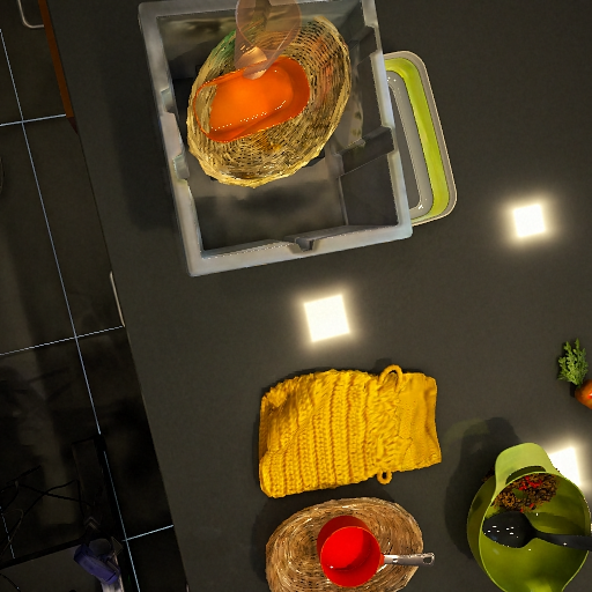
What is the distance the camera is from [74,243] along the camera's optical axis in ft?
5.469

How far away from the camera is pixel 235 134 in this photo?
736 mm

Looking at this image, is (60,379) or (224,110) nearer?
(224,110)

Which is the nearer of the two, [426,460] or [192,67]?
[192,67]

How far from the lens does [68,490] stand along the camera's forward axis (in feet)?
5.535

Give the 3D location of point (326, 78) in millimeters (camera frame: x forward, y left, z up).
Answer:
(767, -39, 279)

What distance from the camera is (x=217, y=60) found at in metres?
0.718

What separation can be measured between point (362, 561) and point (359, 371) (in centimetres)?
28.3

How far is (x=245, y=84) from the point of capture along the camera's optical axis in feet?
2.459

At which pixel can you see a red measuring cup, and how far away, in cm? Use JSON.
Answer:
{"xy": [338, 542], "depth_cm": 88.5}

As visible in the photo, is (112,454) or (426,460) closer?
(426,460)

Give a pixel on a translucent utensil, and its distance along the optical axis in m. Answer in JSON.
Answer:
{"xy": [286, 21], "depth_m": 0.659}

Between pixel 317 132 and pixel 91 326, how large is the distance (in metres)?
1.153

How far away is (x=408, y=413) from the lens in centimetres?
90.5

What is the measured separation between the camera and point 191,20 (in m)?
0.675

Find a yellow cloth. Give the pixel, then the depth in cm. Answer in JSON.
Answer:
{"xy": [367, 426], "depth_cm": 88.3}

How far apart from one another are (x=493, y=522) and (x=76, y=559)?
2.053ft

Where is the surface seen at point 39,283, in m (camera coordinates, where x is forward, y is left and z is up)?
(1.651, 0.706, 0.033)

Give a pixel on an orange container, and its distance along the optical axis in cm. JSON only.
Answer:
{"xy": [286, 91], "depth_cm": 76.8}

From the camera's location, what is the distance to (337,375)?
874mm

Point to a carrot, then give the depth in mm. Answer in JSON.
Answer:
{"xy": [583, 389], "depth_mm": 947}

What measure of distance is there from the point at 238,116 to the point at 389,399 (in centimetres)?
45.5
